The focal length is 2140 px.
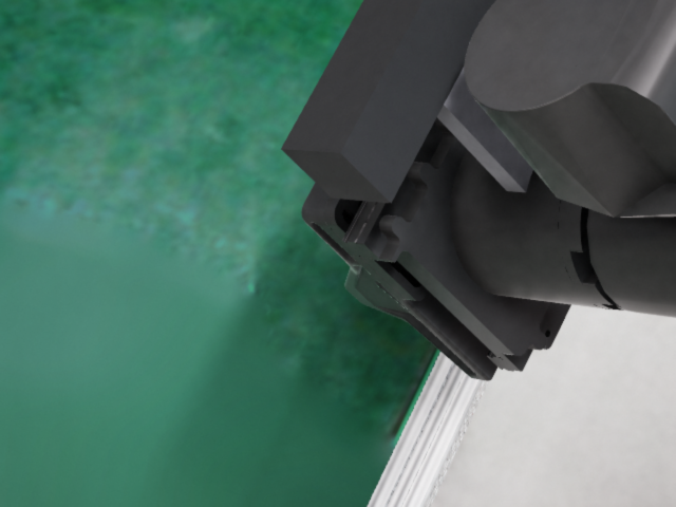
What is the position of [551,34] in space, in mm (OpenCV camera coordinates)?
(58, -59, 576)

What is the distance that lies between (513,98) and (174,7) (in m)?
0.312

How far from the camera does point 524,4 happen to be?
59.1cm

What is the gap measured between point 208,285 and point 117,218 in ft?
0.148

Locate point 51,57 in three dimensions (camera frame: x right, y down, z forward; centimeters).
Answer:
(-11.3, -7.8, 84.6)

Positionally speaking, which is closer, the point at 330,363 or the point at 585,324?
the point at 330,363

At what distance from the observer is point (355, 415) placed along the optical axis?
79.2 cm

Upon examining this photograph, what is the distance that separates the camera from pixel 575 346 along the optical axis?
3.331 feet

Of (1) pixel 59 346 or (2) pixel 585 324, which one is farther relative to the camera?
(2) pixel 585 324

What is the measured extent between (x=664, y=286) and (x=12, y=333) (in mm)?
287

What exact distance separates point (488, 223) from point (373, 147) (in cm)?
7.1

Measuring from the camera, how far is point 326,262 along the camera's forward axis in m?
0.815

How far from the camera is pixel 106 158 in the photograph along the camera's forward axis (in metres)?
0.830

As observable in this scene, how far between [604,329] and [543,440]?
0.208ft

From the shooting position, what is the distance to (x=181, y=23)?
2.795 feet

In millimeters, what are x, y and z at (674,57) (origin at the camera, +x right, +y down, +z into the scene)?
(86, -50, 550)

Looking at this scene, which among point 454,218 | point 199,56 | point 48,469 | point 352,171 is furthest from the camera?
point 199,56

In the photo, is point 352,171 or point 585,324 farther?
point 585,324

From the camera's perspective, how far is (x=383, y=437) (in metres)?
0.789

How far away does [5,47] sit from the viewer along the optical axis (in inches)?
33.39

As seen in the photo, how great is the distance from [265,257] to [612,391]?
25.6 centimetres

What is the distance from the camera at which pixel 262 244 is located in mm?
817

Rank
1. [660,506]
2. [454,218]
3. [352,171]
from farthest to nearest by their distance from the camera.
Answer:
1. [660,506]
2. [454,218]
3. [352,171]
